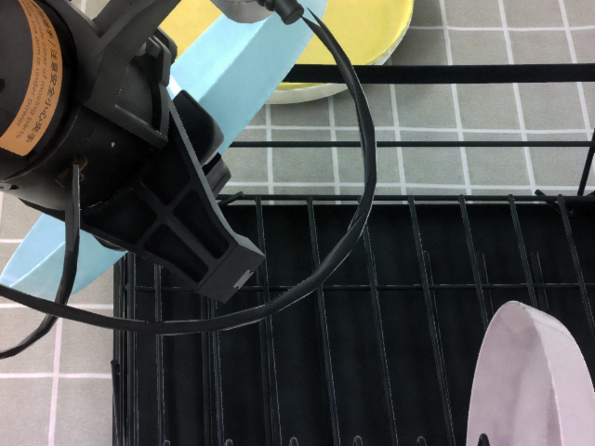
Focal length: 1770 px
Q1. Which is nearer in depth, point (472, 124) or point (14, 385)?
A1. Point (14, 385).

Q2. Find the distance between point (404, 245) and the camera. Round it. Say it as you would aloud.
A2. Ninety-nine centimetres.

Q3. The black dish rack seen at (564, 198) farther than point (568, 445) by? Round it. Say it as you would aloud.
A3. Thirty-one centimetres.

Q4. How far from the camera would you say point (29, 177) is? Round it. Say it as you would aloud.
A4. Fifty-one centimetres.

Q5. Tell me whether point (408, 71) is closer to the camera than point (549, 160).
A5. Yep.

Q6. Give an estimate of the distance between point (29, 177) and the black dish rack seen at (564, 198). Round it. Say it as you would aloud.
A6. Fifty-three centimetres.

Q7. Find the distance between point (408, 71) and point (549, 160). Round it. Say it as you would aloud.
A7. Eighteen centimetres.

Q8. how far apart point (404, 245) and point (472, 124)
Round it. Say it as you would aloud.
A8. Twelve centimetres.

